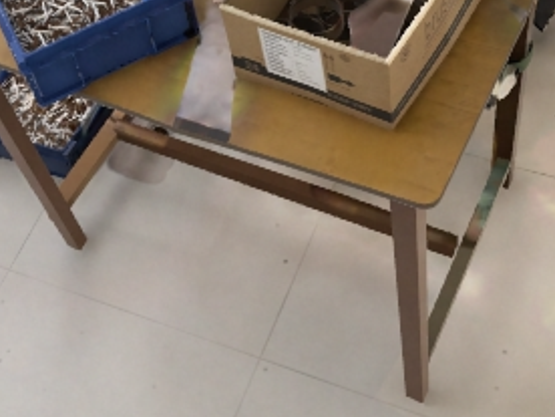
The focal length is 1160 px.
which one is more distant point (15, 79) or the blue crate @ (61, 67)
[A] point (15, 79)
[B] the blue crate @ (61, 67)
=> A
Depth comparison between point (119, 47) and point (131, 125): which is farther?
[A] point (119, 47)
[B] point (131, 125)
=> B
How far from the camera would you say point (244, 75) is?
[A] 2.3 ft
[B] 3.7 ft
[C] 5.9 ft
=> C
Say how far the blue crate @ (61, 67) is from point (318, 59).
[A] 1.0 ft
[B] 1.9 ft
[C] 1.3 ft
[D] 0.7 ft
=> C
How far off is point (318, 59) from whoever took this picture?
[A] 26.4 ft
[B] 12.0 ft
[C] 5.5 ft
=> C
